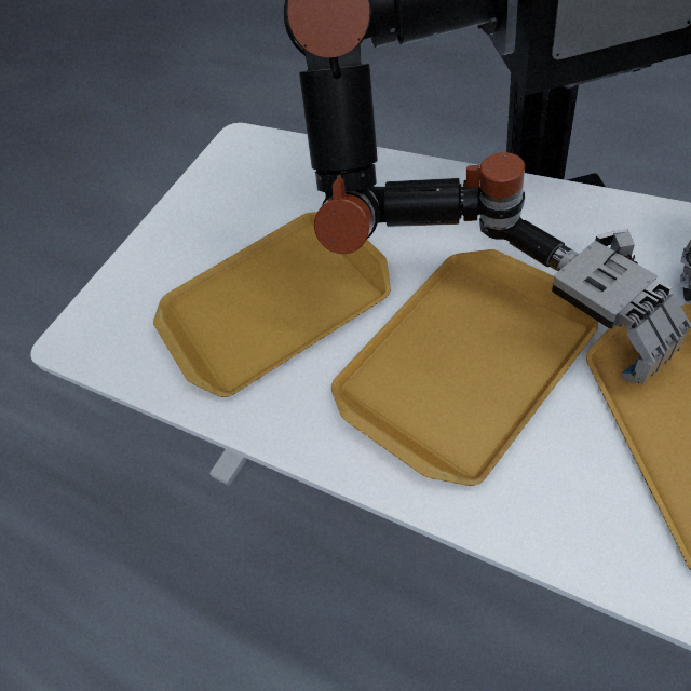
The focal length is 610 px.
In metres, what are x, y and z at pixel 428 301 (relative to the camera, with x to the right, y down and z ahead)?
(0.156, -0.083, 1.148)

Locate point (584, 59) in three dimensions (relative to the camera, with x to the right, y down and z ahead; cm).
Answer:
(38.9, -46.5, 98.7)

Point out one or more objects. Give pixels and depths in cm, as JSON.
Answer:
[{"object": "tray", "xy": [509, 337], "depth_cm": 107.3}]

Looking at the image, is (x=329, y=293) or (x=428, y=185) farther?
(x=329, y=293)

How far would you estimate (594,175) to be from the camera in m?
1.765

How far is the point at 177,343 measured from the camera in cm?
116.0

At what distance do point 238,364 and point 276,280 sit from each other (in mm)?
209

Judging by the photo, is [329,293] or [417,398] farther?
[329,293]

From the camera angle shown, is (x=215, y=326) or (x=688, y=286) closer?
(x=688, y=286)

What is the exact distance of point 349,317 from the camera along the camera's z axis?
1.142 metres

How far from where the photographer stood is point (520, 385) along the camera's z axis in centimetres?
101.4

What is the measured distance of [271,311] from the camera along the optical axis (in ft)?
3.936

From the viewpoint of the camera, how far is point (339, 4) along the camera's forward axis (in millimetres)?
865

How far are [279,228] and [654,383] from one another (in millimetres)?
791

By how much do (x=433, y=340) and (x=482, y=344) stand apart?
8.6 cm

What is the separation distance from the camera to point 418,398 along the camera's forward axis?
40.67 inches

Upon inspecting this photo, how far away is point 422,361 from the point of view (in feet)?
3.526

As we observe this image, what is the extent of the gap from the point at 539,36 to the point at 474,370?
0.540 m
